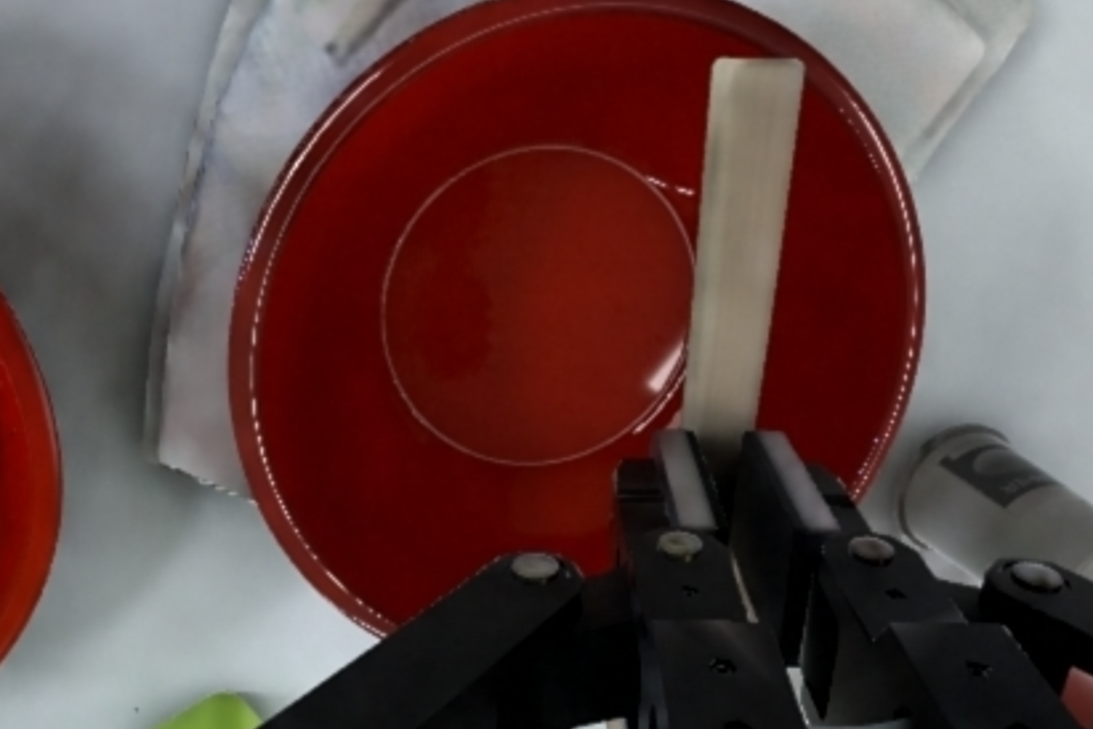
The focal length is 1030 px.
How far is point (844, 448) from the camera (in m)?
0.27
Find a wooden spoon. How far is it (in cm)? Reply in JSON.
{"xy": [743, 99], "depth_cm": 14.2}
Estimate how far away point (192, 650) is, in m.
0.30
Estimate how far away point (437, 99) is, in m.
0.23
